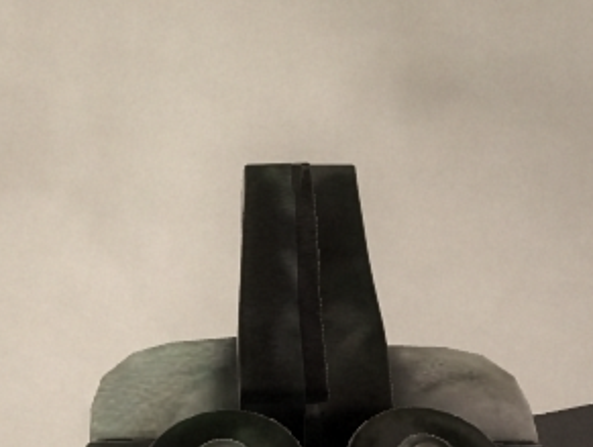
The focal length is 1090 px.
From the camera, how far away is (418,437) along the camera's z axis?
3.16 inches

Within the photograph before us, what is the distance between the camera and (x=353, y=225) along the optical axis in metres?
0.106

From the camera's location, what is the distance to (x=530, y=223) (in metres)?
0.164

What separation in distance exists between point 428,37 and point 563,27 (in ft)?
0.057

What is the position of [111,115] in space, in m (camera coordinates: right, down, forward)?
(-0.025, -0.015, 0.146)

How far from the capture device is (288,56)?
141mm

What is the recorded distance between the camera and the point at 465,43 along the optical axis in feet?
0.465

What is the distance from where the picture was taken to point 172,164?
0.153m

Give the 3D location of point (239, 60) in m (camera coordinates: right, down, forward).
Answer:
(-0.007, -0.021, 0.141)

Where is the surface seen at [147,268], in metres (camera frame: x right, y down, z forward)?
(-0.023, 0.007, 0.166)

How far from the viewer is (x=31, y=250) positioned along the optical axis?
0.162 metres

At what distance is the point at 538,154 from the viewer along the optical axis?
0.155m

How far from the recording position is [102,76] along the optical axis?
14.2cm
